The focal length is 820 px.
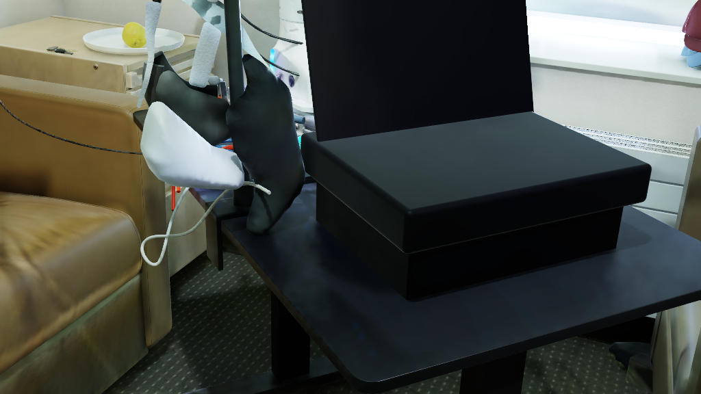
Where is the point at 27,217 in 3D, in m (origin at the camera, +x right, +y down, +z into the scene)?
(-0.694, 0.043, 1.770)

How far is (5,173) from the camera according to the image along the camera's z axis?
6.604 ft

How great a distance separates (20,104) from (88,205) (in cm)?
28.4

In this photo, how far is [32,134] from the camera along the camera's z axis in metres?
1.934

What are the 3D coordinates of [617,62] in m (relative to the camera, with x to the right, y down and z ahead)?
(0.670, -0.338, 2.068)

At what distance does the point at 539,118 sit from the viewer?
1.245 metres

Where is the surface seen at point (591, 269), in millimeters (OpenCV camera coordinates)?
(316, 95, 1078)

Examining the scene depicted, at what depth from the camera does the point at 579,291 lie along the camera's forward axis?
3.358 feet

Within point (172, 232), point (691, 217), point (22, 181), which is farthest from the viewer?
point (172, 232)

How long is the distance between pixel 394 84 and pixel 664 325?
106.9 cm

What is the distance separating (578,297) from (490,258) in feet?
0.382

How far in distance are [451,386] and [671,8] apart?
1.200 m

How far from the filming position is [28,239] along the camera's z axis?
168.0 centimetres

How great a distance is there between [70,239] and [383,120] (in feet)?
2.865

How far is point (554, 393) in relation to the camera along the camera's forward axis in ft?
6.771

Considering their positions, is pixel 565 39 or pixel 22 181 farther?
pixel 565 39

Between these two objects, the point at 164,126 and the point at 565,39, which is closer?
the point at 164,126

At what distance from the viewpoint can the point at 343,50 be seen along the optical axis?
44.25 inches

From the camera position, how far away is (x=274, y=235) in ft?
3.771

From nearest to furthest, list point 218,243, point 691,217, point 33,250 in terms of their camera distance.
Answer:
point 218,243, point 33,250, point 691,217

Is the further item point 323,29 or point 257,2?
point 257,2

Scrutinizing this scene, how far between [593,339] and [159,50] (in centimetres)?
141.5

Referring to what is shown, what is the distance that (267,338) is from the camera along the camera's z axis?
7.321 ft
